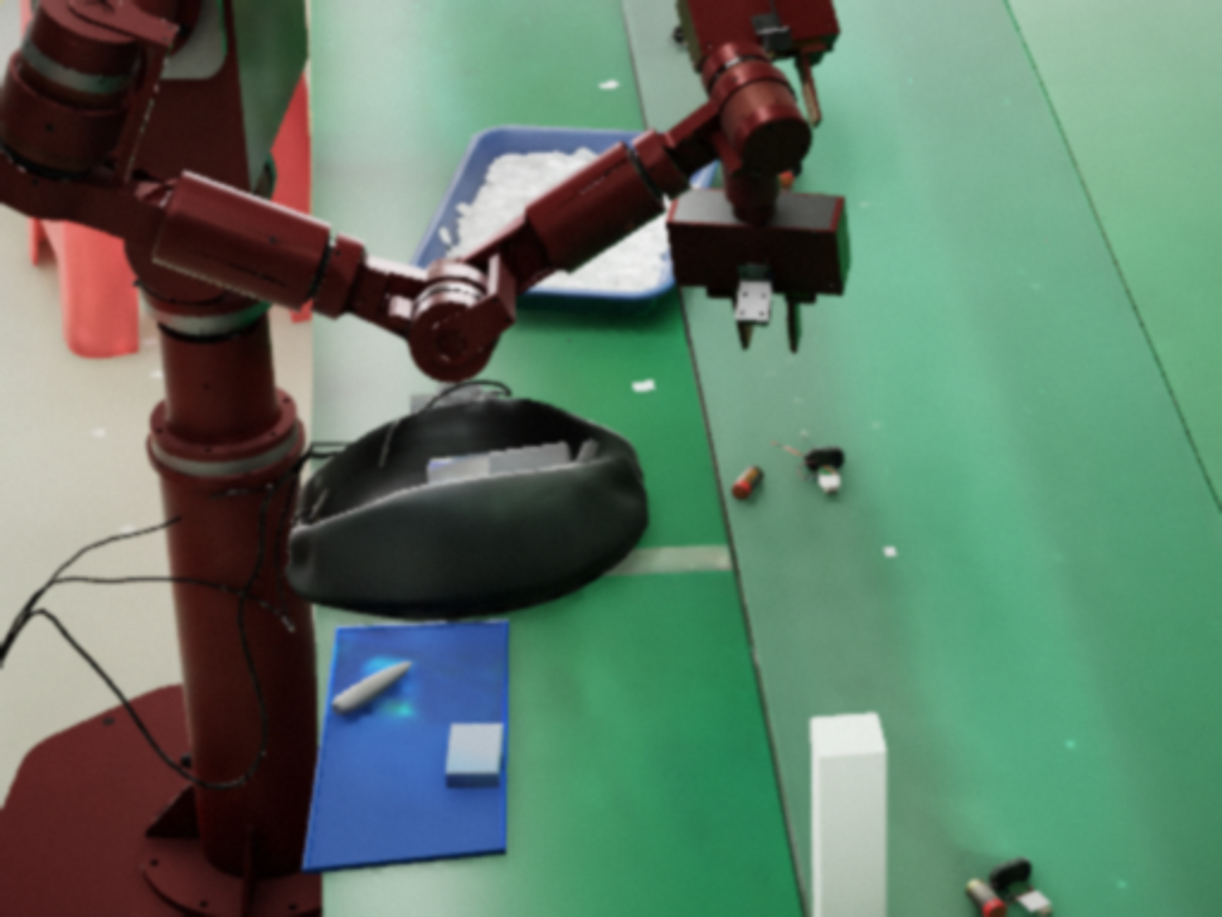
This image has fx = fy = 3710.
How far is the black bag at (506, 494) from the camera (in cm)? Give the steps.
Physical size ≈ 30.1 cm
Endpoints: (291, 521), (643, 477)
Size in pixels = √((643 − 291)² + (521 − 477)²) = 355 px
Depth = focal length × physical size / size in pixels = 3710 × 30.1 / 355 = 314.6 cm
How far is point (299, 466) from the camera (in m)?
3.226
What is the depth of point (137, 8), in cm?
278.9
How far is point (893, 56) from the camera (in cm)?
387.6
